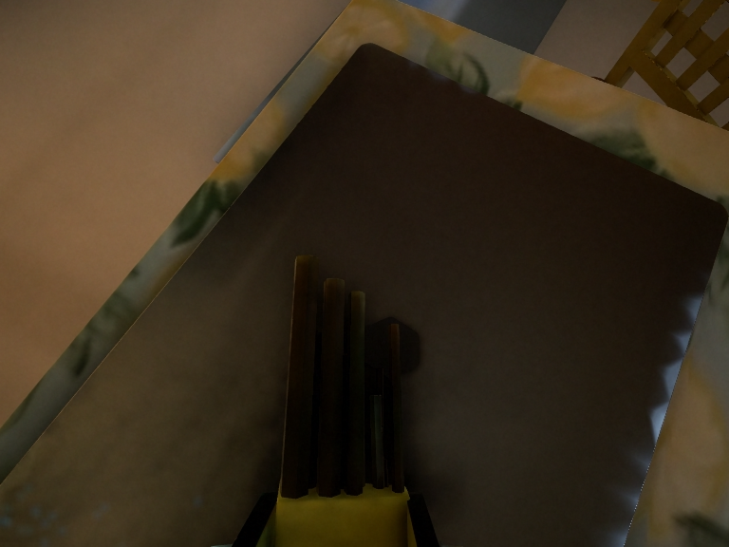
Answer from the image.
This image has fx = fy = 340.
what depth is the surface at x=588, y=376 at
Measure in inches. approx. 6.4 inches
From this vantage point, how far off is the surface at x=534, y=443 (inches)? approx. 6.0 inches
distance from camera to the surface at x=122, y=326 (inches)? approx. 7.3 inches
